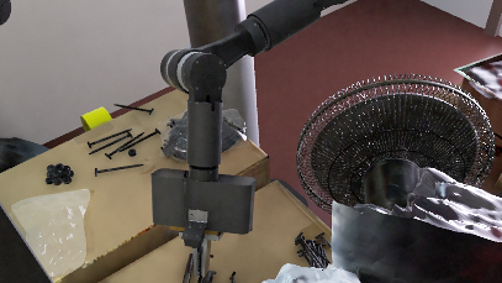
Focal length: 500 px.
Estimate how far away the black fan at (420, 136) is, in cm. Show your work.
Physical size: about 48.9 cm
Opposite edges: (296, 159), (490, 124)
Apparent size = sqrt((490 - 296)^2 + (159 - 124)^2) = 197 px
Distance = focal length * physical size / apparent size = 500 * 48.9 / 197 = 124.1 cm
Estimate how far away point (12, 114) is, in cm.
219.9
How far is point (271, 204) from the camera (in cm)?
91.6
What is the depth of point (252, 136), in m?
1.545
